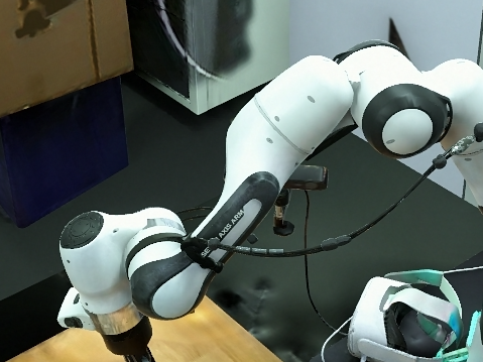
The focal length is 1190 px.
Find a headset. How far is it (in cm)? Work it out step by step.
Pixel: (393, 298)
Edges: (354, 312), (462, 325)
Size in pixels = sqrt((462 - 354)^2 + (325 - 312)^2) = 109 px
True size ≈ 18.7 cm
Depth = focal length * true size / size in pixels = 1190 * 18.7 / 109 = 204.2 cm
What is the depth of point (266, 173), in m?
1.593
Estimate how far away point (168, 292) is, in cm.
160.1
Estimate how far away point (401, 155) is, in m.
1.582
